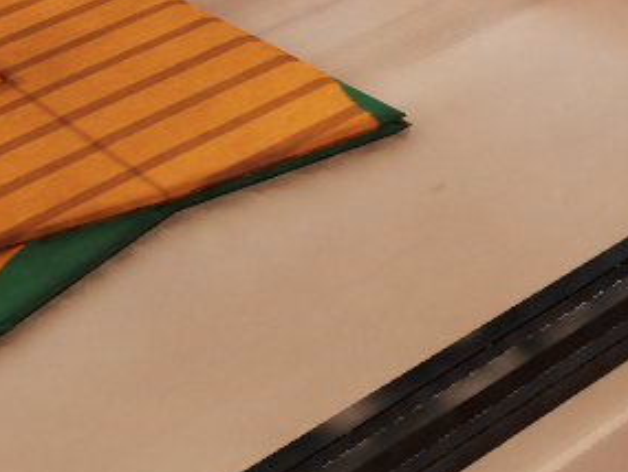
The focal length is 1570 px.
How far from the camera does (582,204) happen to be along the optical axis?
1.530 feet

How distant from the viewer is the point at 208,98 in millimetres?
545

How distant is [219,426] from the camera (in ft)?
1.353

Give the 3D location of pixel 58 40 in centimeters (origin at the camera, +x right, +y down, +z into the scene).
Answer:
(-9.7, -7.4, 60.6)

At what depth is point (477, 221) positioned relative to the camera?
469mm

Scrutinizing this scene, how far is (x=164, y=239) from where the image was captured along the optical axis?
1.616 ft

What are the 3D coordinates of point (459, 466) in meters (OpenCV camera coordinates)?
(0.035, 0.055, 0.379)

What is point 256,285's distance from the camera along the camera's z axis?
46.2cm

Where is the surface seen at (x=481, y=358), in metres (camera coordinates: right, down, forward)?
(0.042, 0.030, 0.390)

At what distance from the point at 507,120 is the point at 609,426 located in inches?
6.17

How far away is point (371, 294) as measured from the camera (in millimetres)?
448

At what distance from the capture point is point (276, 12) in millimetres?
616

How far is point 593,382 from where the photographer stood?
39.7 centimetres
